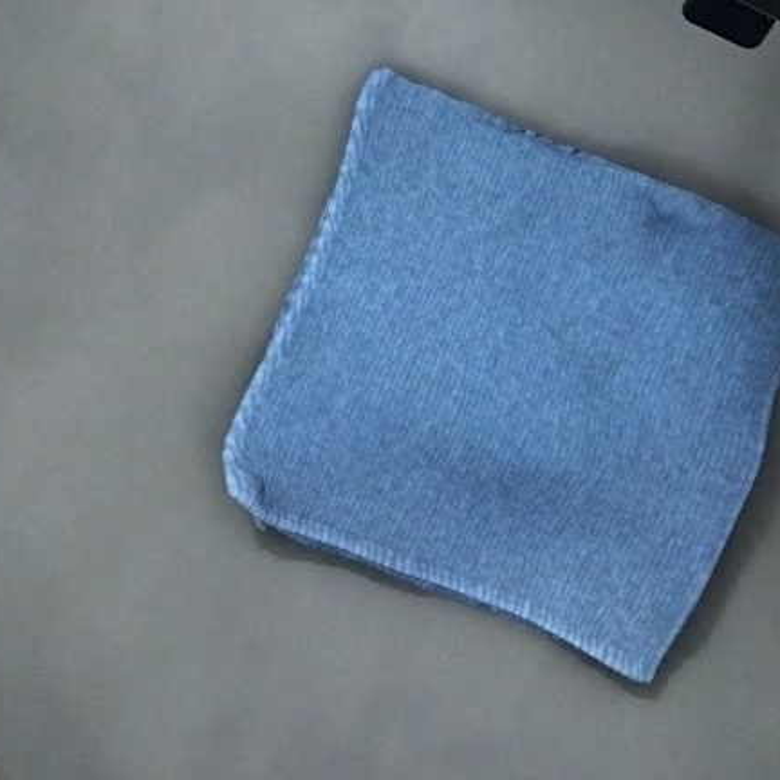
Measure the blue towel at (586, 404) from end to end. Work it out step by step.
True size ≈ 15.1 cm
Opposite edges: (291, 285), (756, 473)
Size in pixels = sqrt((756 - 291)^2 + (473 - 285)^2) = 502 px
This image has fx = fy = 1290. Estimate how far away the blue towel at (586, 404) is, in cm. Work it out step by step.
Distance = focal length * true size / size in pixels = 1290 * 15.1 / 502 = 38.8 cm
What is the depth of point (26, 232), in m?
0.427
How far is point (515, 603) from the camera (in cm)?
40.3
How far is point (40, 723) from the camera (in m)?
0.425
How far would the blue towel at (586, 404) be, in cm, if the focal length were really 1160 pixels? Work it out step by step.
Distance = focal length * true size / size in pixels = 1160 * 15.1 / 502 = 34.9 cm
